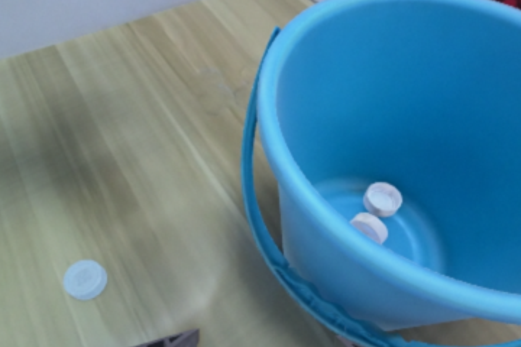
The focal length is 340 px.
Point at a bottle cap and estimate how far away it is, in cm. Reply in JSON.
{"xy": [83, 273], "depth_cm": 28.7}
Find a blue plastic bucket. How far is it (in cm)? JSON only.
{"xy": [473, 104], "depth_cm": 25.3}
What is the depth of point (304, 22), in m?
0.19
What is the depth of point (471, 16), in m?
0.22
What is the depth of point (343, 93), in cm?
25.9
